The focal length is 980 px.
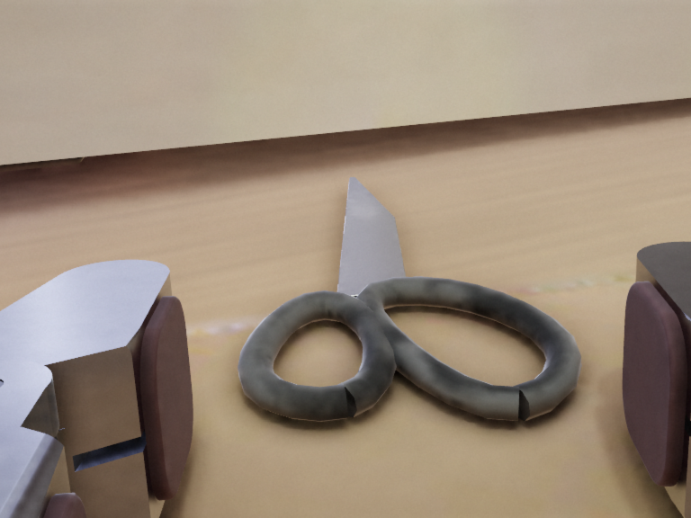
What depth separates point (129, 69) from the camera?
0.29m

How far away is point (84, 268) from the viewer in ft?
0.61

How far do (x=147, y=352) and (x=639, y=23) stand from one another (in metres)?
0.25

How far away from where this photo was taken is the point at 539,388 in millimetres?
190

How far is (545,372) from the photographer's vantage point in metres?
0.20

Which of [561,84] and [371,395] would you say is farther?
[561,84]

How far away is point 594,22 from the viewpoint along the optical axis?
33.7 cm

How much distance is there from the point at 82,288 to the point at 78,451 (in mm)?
37

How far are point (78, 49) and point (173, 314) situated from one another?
0.475 ft

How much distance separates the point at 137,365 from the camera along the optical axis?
0.494 feet

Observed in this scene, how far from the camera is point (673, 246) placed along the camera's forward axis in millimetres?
182

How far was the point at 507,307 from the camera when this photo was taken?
0.729 ft

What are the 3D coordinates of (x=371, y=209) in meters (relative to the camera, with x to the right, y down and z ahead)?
(0.007, -0.014, 0.283)

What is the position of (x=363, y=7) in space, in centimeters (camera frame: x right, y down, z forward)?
(0.6, -7.9, 30.8)

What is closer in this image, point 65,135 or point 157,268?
point 157,268

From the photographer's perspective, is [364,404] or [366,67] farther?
[366,67]
